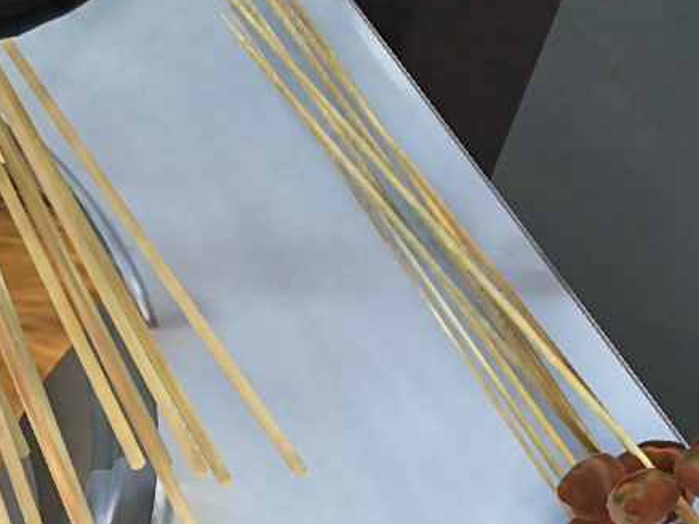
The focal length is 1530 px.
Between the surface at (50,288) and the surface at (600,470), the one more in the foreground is the surface at (50,288).
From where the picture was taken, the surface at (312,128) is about 57.7 cm away.
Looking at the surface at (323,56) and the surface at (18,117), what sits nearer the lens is the surface at (18,117).
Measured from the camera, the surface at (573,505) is 46.3 cm away.
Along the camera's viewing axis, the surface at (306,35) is 60.7 cm out.
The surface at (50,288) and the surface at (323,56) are 31.6 cm apart.
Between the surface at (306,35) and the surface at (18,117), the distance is 28.9 cm.
